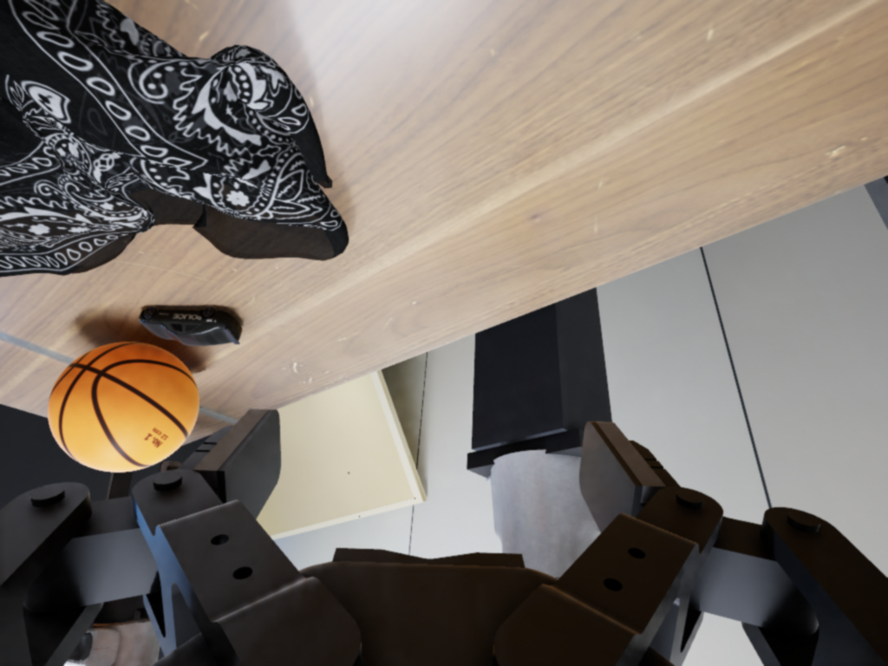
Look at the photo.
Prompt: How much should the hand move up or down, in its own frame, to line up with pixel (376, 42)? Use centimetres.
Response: Up by 14 centimetres

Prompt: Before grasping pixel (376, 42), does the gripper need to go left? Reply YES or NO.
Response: YES

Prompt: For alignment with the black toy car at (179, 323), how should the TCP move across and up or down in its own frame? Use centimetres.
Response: Left by 21 centimetres, down by 3 centimetres

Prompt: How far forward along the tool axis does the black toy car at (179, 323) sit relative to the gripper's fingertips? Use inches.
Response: 11 inches

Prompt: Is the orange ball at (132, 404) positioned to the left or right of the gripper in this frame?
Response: Left

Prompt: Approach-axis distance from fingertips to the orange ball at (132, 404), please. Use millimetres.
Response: 261 millimetres

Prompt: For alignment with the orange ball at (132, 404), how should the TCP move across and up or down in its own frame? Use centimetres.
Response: Left by 25 centimetres, down by 9 centimetres

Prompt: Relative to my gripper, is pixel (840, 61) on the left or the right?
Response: Right

